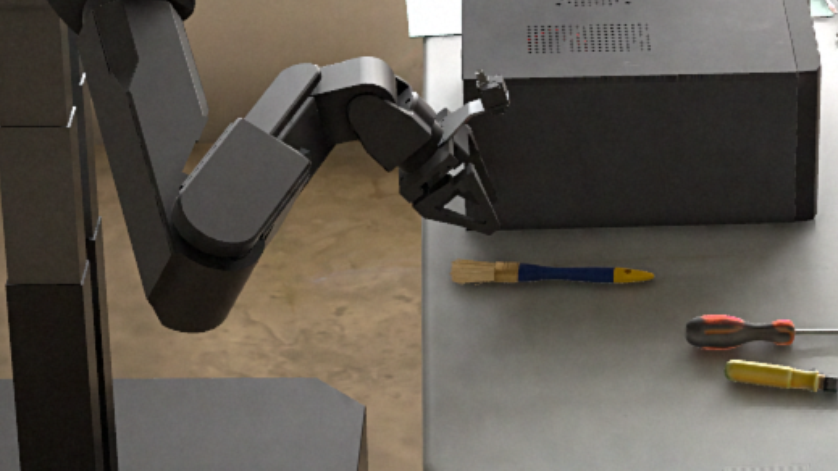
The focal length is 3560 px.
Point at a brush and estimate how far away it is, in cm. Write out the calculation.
Pixel: (493, 271)
Endpoints: (450, 270), (647, 270)
Apparent span = 647 - 450 = 197 px
Physical span ≈ 19.2 cm
Depth = focal length × physical span / apparent span = 3560 × 19.2 / 197 = 347.0 cm
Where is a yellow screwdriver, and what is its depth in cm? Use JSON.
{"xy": [824, 383], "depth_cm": 330.6}
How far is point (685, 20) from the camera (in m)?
3.632
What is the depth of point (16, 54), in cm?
360.2
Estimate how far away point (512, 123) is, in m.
3.530
